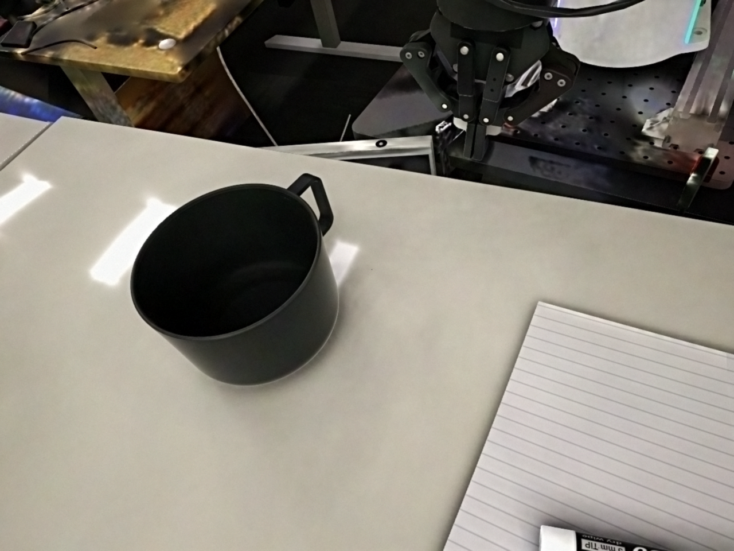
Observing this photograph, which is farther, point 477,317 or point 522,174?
point 522,174

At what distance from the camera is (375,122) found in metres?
0.756

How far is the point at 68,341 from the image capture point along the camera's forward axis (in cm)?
43.4

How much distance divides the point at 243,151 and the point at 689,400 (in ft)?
1.455

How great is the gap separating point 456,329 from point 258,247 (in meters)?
0.169

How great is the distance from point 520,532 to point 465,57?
0.305 m

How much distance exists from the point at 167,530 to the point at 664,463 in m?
0.295

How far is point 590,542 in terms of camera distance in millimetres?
260

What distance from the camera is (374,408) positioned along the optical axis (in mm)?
350

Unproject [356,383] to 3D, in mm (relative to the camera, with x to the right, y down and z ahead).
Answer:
(-7, 74, 363)

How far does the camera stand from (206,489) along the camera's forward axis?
0.339m

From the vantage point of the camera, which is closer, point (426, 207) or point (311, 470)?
point (311, 470)

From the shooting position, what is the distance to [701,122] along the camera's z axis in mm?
558

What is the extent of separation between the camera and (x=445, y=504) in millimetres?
306

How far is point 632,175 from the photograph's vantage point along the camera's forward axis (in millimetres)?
606

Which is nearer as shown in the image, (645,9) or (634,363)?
(634,363)

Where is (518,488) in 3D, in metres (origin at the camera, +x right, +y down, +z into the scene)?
(0.085, 0.119, 0.297)

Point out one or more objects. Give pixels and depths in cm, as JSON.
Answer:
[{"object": "black cup", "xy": [242, 280], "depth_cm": 43.0}]
